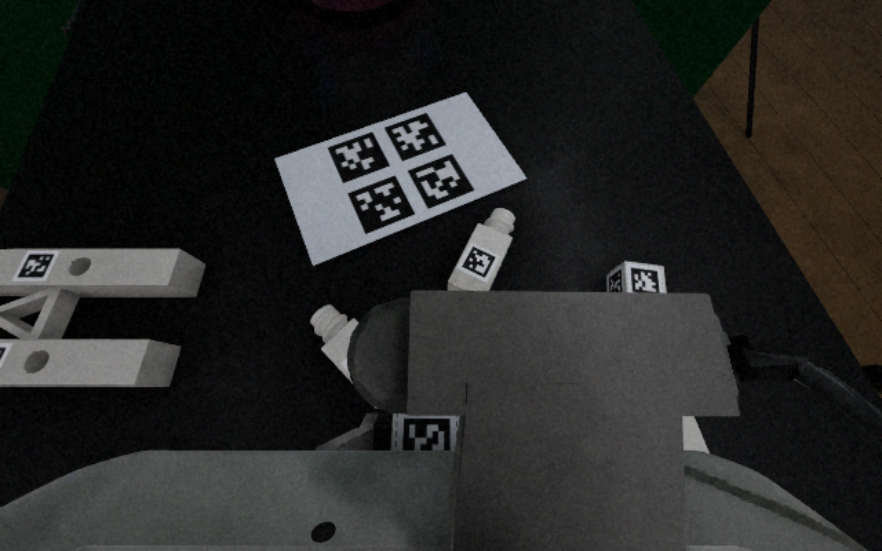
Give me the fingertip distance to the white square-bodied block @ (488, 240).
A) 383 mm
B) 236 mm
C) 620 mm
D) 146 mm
D
